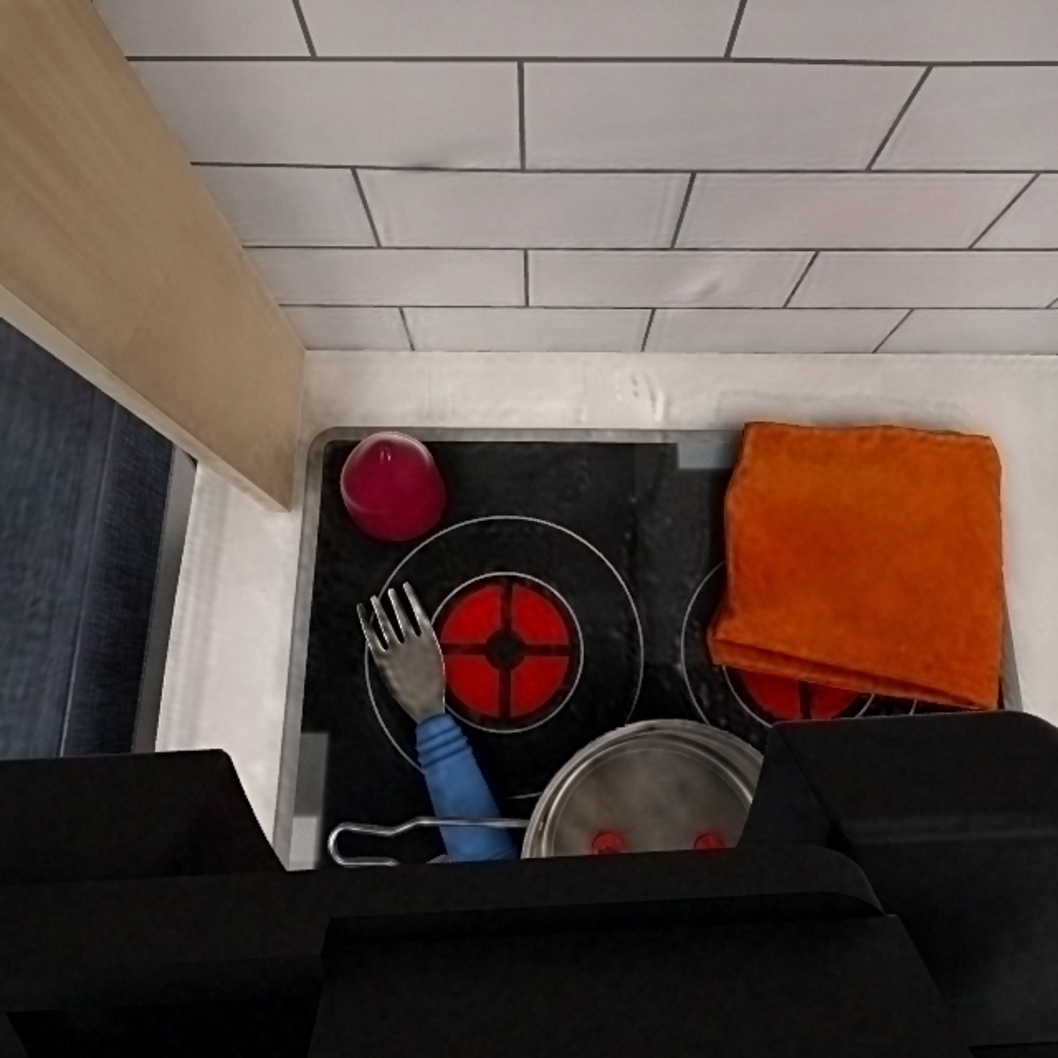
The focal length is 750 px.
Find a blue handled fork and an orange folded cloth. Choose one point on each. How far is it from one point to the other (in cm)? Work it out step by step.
Blue handled fork: pixel (410, 673), depth: about 28.4 cm
Orange folded cloth: pixel (857, 546), depth: about 28.9 cm
Difference across the image: about 17.9 cm
Depth difference = 28.9 - 28.4 = 0.5 cm
Total distance = sqrt(difference across the image^2 + depth difference^2) = sqrt(17.9^2 + 0.5^2) = 17.9 cm
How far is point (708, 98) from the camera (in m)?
0.190
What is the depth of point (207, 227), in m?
0.226
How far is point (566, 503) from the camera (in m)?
0.302
